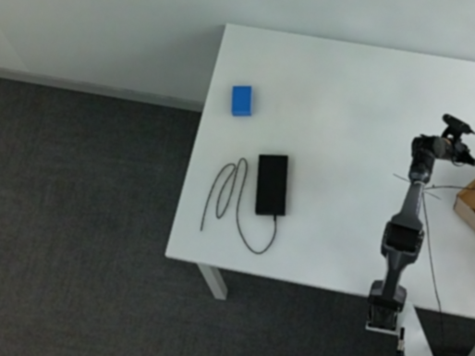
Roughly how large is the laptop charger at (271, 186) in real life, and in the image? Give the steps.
Physical span ≈ 19.1 cm
Edges: (270, 215), (273, 154)
Span in pixels = √((273 - 270)² + (215 - 154)²) = 61 px
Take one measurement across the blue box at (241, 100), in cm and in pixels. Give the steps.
Physical span ≈ 9.6 cm
Edges: (241, 86), (241, 116)
Span in pixels = 116 - 86 = 30 px
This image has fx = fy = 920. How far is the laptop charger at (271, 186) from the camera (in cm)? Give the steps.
Depth = focal length × physical span / span in pixels = 920 × 19.1 / 61 = 288.1 cm
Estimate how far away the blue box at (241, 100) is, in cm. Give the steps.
Depth = focal length × physical span / span in pixels = 920 × 9.6 / 30 = 294.4 cm
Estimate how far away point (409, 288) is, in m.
2.637
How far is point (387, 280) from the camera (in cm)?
234.6
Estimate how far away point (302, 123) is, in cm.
287.3
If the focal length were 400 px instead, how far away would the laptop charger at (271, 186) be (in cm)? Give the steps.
Depth = focal length × physical span / span in pixels = 400 × 19.1 / 61 = 125.2 cm
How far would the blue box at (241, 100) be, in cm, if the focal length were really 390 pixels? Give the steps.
Depth = focal length × physical span / span in pixels = 390 × 9.6 / 30 = 124.8 cm
